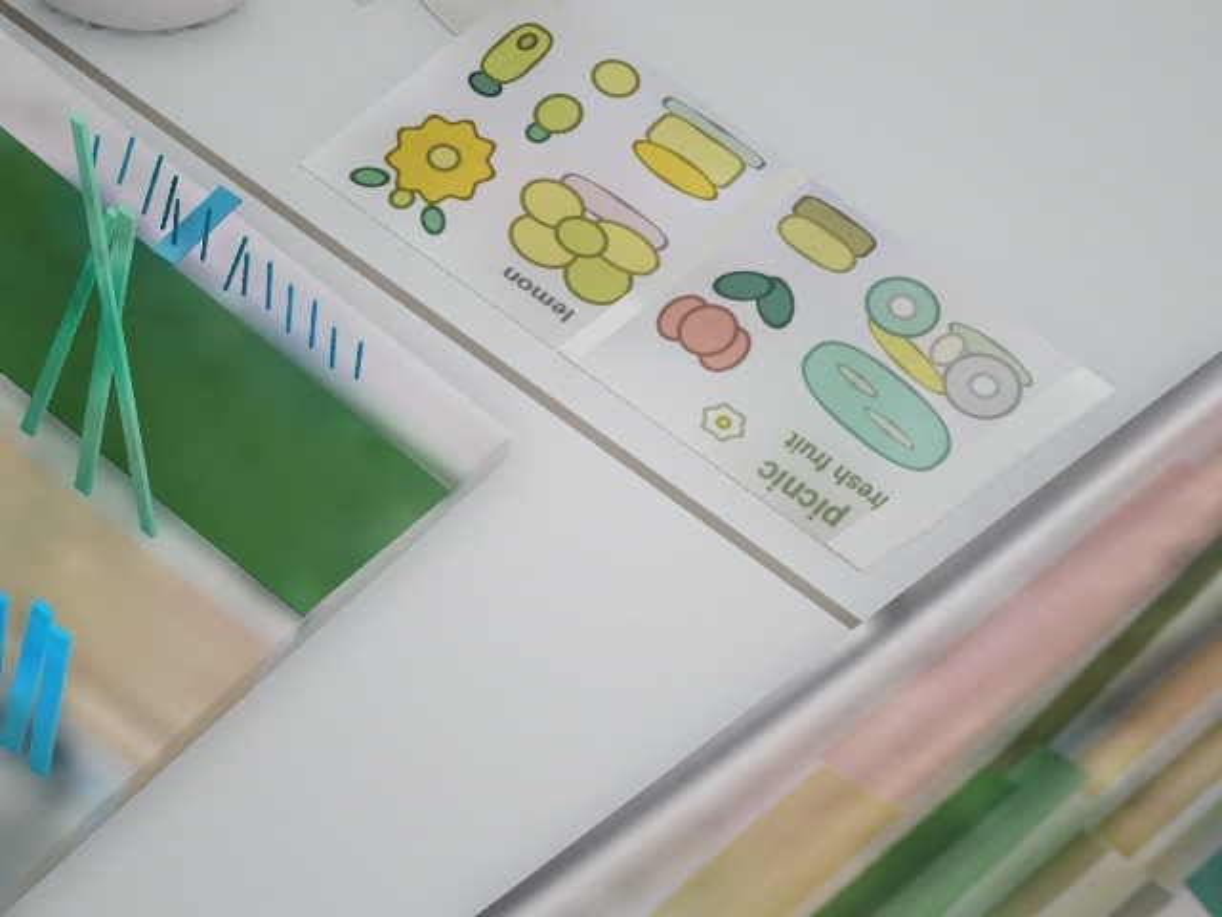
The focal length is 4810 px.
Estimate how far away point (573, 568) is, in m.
0.891
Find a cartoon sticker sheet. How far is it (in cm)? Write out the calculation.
Location: (606, 262)
Opposite edges: (407, 76), (991, 483)
Apparent size = √((991 − 407)² + (483 − 76)²) = 712 px
Real size ≈ 14.3 cm
Distance from the camera = focal length × real size ÷ apparent size = 4810 × 14.3 ÷ 712 = 96.6 cm
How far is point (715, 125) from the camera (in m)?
0.951
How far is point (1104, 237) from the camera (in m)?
0.949
